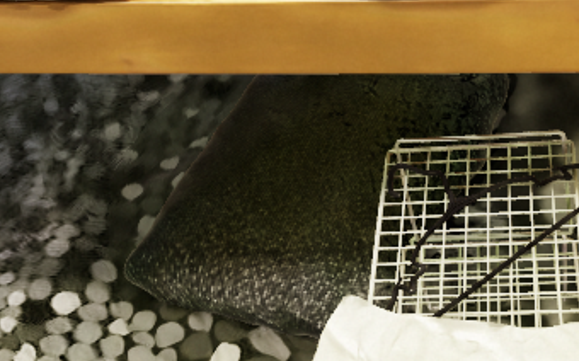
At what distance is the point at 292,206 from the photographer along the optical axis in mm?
1700

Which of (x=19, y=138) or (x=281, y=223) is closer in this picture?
(x=281, y=223)

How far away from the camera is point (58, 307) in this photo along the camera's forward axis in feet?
5.855

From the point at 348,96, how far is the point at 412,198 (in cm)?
22.9

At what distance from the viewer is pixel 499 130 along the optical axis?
6.432ft

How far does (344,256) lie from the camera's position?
5.371ft

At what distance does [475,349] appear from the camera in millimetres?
1158

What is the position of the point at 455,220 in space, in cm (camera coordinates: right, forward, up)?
(28.1, 181.3, -6.8)

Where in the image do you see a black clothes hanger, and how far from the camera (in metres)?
(450, 213), 1.335 metres

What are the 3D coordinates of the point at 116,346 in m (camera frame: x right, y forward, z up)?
(-0.273, 1.724, -0.262)

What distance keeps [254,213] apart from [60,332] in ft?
1.195

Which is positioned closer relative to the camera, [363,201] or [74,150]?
[363,201]

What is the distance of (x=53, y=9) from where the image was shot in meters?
1.121

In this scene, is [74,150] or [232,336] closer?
[232,336]

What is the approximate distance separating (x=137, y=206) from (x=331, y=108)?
15.78 inches

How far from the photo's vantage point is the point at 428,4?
41.23 inches

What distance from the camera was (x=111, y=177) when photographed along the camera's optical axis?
6.577 ft

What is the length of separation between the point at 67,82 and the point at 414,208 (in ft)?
2.981
